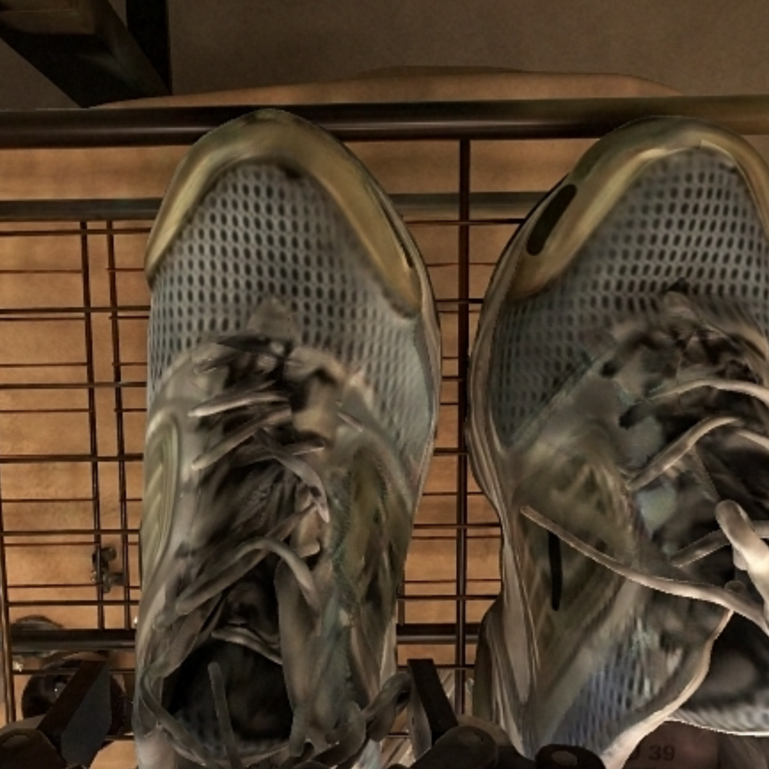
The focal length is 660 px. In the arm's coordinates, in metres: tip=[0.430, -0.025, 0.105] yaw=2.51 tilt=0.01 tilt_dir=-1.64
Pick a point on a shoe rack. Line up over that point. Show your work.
Shoe rack: pixel (377, 119)
Where the gripper would land: (268, 620)
Gap right in the picture ≈ 0.040 m
Gap up in the picture ≈ 0.182 m
Picture right, in the arm's axes = (cos(yaw), sin(yaw)) = (cos(2.51), sin(2.51)) = (-0.807, 0.590)
Picture up, in the arm's axes = (-sin(yaw), cos(yaw)) = (-0.590, -0.807)
Move = gap right × picture right + gap up × picture up = 0.040 × (-0.807, 0.590) + 0.182 × (-0.590, -0.807) = (-0.140, -0.123) m
Target = tip + move = (0.430, -0.025) + (-0.140, -0.123) = (0.290, -0.148) m
Length of the move = √((-0.140)² + (-0.123)²) = 0.186 m
Lined up before moving (within 0.02 m)? 0.186 ≥ 0.02, so no
